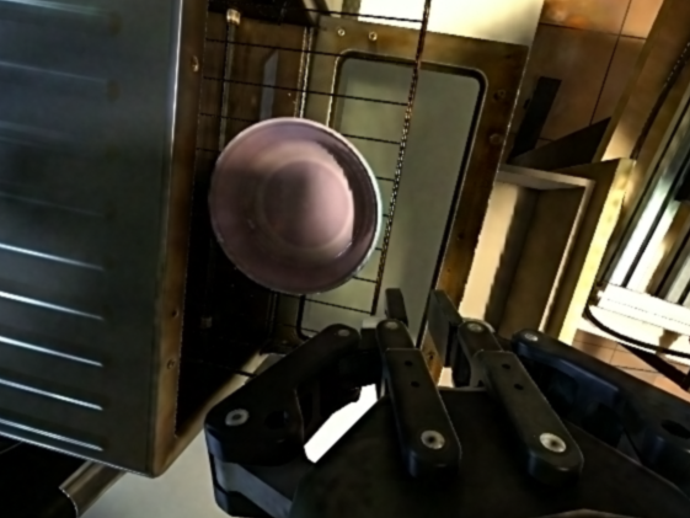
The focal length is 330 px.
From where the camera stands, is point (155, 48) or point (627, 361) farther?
point (627, 361)

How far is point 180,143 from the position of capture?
0.552ft

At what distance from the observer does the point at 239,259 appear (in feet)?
0.782

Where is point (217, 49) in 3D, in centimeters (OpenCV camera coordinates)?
(-12.4, -20.5, 33.6)

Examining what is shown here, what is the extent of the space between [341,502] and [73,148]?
0.200 m

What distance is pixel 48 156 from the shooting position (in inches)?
6.95

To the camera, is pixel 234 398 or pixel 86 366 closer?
pixel 234 398

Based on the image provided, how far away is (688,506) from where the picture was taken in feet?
0.199

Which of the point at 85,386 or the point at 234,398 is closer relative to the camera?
the point at 234,398

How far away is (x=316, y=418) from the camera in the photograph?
4.17 inches

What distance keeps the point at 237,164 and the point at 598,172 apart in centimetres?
45.3

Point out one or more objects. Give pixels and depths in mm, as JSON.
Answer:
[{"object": "pale pink bowl", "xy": [326, 202], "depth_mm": 249}, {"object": "oven wire rack", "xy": [390, 218], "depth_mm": 253}]

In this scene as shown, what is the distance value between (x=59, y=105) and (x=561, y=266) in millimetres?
530

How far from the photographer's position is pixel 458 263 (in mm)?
327

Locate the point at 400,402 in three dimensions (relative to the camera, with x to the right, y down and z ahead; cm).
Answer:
(1.4, 3.5, 7.8)

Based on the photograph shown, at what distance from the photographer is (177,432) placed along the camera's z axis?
0.228 metres

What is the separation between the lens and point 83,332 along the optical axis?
193mm

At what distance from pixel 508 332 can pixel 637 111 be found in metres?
0.387
